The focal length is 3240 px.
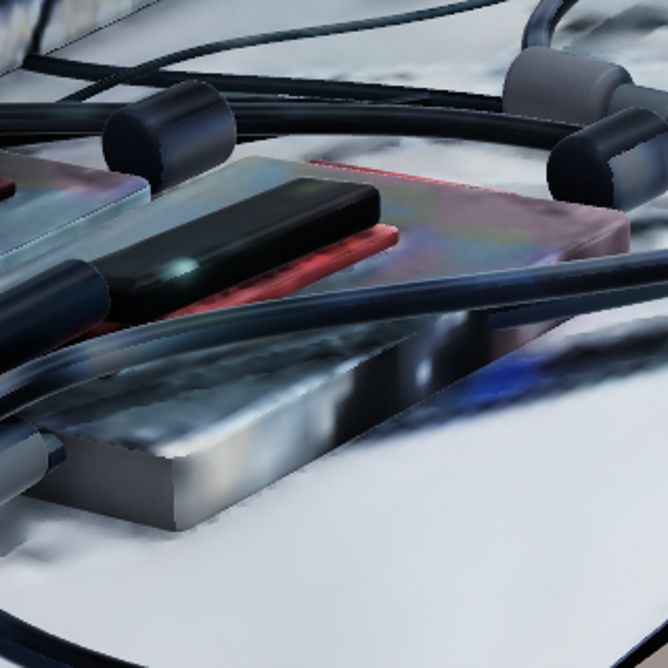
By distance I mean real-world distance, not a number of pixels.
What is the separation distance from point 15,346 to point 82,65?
15.0cm

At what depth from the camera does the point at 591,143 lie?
495mm

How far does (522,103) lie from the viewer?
54.0 centimetres

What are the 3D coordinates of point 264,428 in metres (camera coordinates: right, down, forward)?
(-0.009, 0.013, 0.437)

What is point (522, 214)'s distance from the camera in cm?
49.1

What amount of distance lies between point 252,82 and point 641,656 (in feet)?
0.629

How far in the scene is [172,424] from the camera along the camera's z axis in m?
0.433

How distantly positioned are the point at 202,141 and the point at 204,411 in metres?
0.088

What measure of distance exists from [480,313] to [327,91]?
108 millimetres

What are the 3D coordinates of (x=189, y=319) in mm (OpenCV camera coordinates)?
(-20, -2, 440)

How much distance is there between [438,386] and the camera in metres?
0.464

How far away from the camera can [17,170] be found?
0.512 metres

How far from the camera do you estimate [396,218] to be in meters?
0.491

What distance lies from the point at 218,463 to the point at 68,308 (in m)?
0.031

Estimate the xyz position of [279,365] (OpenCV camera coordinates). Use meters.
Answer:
(-0.007, 0.004, 0.448)

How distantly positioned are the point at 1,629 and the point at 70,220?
0.123 meters

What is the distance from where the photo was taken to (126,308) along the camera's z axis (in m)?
0.451

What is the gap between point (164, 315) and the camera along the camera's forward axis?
17.90 inches
